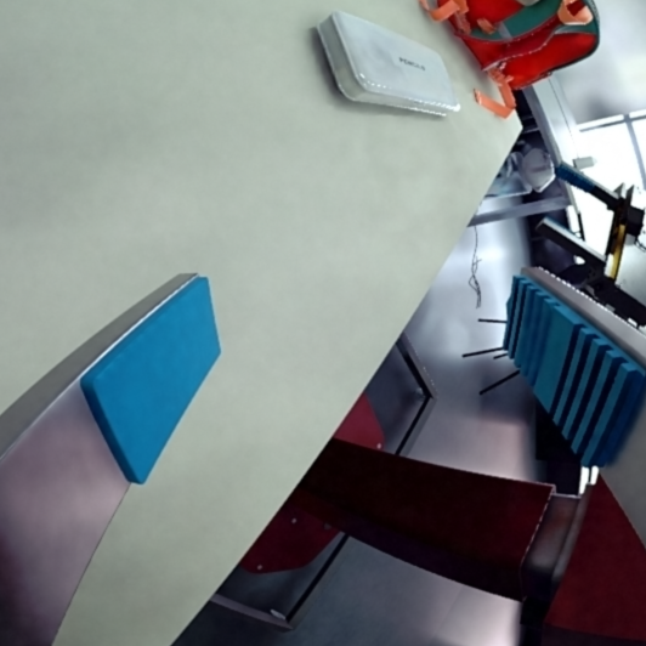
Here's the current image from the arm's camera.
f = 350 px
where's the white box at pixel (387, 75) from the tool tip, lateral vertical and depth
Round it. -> Relative to the jaws and in their own frame, the white box is 3 centimetres right, 12 centimetres up and 24 centimetres forward.
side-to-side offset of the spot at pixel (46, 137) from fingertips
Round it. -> Taken left-right from the claw, the spot at pixel (46, 137) is located 16 centimetres left.
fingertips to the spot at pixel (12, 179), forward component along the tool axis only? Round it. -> The axial distance from the jaws to the spot at pixel (12, 179) is 4 centimetres.
